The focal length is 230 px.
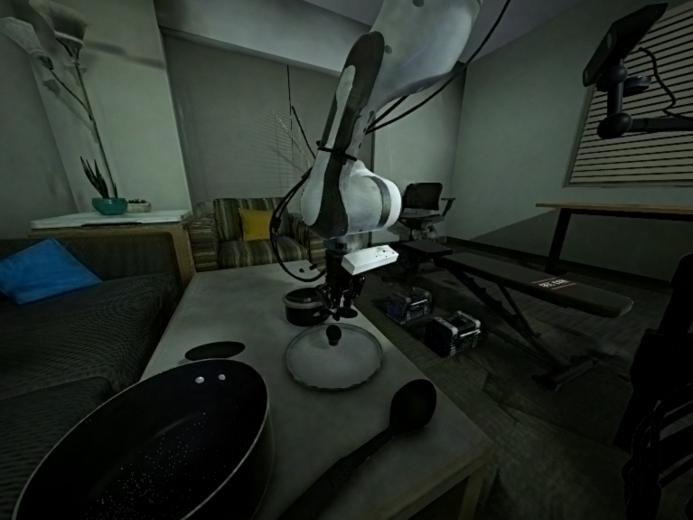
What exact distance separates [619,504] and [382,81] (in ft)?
3.899

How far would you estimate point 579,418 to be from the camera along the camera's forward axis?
87.0 centimetres

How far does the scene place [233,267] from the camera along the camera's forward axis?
1.490 m

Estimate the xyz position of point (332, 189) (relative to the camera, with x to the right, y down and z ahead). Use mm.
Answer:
(-20, -97, 311)

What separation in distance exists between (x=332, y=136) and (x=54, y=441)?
2.211ft

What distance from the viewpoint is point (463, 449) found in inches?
13.87

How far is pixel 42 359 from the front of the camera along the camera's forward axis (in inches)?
21.41

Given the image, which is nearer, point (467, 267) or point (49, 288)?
point (49, 288)

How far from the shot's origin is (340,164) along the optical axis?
0.298 m

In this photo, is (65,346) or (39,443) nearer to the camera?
(39,443)

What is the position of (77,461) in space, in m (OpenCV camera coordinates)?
(-0.319, 0.238, 0.272)

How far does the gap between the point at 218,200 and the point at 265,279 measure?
1.225 meters

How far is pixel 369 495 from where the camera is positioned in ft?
0.983

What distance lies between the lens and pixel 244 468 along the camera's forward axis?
9.58 inches

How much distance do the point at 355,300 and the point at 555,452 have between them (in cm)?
125.6

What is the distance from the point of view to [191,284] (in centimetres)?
97.1

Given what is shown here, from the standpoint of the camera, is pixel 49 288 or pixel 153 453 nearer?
pixel 153 453
